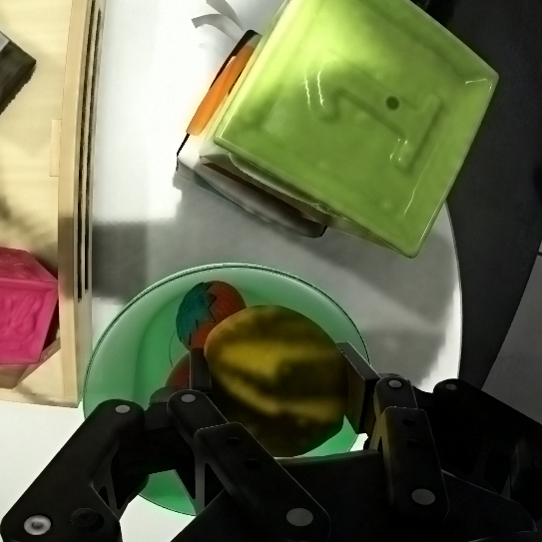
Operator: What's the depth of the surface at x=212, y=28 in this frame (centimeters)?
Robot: around 24.2 cm
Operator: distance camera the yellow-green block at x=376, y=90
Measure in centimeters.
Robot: around 8.7 cm
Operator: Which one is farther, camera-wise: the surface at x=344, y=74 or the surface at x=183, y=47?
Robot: the surface at x=183, y=47
